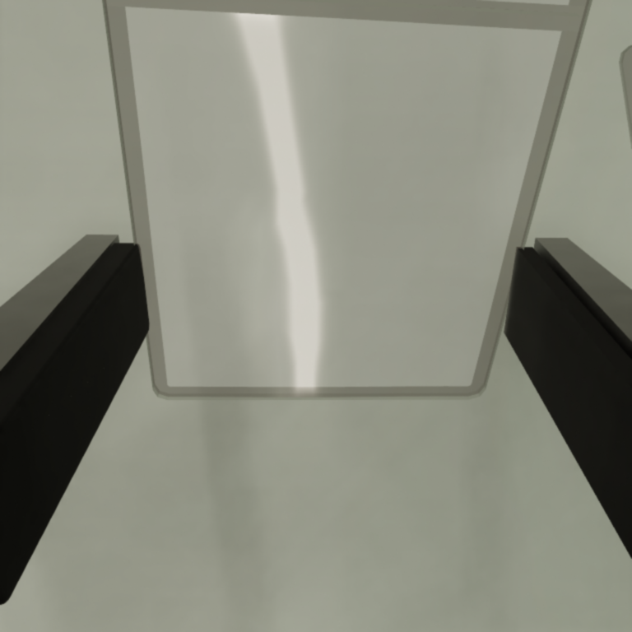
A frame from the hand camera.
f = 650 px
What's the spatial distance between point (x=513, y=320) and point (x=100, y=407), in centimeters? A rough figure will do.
5 centimetres
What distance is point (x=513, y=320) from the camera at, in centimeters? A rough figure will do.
8 centimetres
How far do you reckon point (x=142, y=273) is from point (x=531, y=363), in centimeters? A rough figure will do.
5 centimetres
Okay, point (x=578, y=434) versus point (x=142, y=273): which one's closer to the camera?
Point (x=578, y=434)
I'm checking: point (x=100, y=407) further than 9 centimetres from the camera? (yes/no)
No
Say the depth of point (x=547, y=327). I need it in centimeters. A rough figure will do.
7 centimetres
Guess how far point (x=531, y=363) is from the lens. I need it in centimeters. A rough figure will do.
8 centimetres
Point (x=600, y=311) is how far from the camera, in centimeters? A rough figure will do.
6 centimetres
